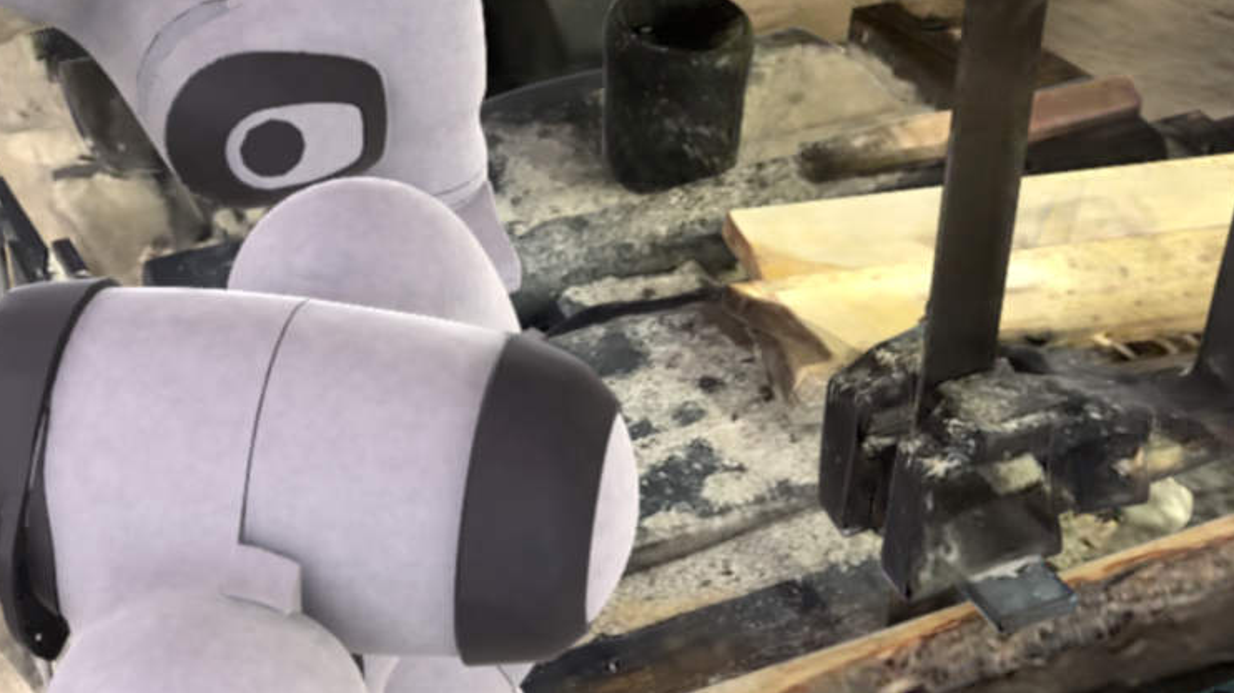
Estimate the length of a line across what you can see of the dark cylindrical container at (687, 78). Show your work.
True span ≈ 12.5 cm
Edges: (604, 83), (746, 83)
Span in the image = 746 - 604 = 142 px
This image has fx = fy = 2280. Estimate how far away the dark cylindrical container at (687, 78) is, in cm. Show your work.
Distance = focal length · true span / span in the image = 2280 · 12.5 / 142 = 200.7 cm
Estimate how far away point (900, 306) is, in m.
1.670
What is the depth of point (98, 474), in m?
0.670
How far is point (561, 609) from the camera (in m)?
0.686
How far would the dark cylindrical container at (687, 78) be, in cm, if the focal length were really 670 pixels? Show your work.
Distance = focal length · true span / span in the image = 670 · 12.5 / 142 = 59.0 cm
